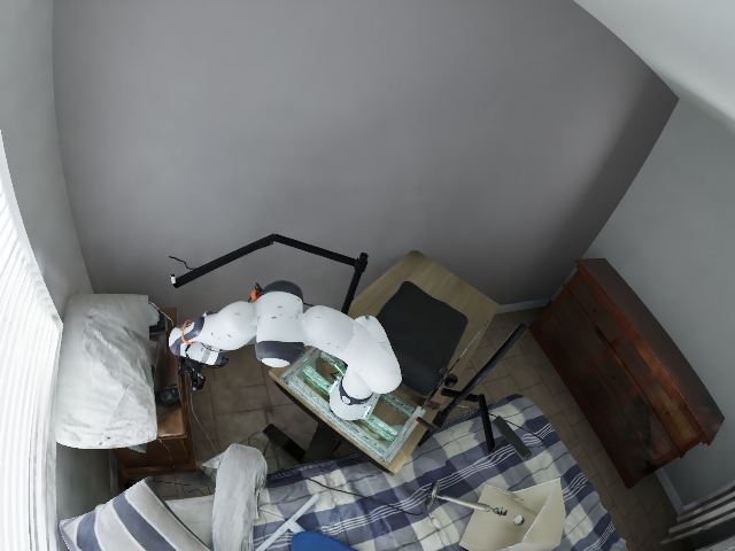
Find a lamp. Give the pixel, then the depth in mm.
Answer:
(489, 524), 1148 mm

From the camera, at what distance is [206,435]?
5.746 feet

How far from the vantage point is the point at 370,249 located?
2.071 metres

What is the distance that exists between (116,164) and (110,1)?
64.9 centimetres

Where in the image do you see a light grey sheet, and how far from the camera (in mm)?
(237, 488), 1045 mm

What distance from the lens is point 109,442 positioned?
2.891ft

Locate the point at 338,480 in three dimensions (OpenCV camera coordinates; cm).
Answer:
(-10.9, 76.0, 122.2)

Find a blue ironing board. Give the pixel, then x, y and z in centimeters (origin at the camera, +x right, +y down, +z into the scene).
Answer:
[316, 538], at (-16.6, 85.8, 98.2)

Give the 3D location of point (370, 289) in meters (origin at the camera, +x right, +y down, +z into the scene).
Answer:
(0.014, 0.072, 1.851)

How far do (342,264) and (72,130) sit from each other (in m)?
1.531

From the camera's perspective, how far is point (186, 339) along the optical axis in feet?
3.145

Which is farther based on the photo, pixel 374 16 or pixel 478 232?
pixel 478 232

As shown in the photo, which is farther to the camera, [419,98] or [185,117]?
[419,98]

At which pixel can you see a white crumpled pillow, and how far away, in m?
(94, 401), 0.918 m

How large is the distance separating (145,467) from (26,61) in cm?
175.5

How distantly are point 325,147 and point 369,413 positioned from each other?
1.098 metres

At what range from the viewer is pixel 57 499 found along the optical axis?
73.3cm

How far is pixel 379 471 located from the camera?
1.263 metres

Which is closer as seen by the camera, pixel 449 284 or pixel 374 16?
pixel 374 16

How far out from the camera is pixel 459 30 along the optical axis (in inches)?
50.71

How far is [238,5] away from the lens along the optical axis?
3.180 ft
